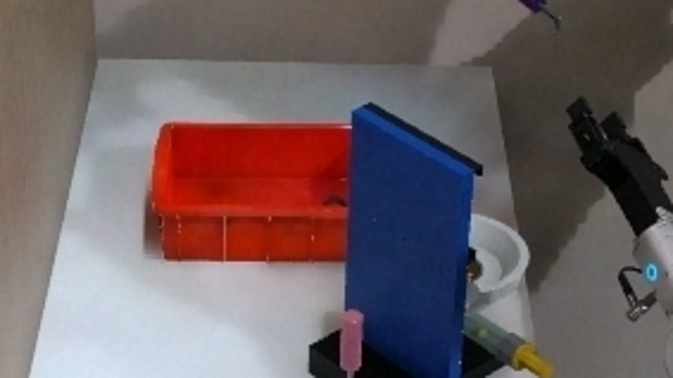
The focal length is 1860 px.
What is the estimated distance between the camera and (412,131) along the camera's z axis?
1676 millimetres

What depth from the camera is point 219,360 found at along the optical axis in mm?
1847

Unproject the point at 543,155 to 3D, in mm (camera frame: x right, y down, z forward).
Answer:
(271, -44, 2441)

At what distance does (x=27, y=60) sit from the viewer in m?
1.777

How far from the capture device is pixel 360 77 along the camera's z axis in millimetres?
2336

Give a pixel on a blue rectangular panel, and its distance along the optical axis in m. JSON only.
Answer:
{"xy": [410, 300], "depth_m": 1.739}

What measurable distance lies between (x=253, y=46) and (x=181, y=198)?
13.29 inches

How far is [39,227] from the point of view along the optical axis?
188.0 cm

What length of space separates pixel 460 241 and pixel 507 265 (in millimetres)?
151

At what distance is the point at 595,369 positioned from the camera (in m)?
2.630

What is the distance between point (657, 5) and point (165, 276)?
756mm

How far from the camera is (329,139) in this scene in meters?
2.094

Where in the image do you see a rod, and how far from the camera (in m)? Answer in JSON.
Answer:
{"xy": [353, 341], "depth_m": 1.494}

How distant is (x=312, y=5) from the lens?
2322mm

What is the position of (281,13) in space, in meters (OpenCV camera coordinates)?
(-0.069, -0.220, 2.327)

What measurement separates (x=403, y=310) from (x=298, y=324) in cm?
18.0
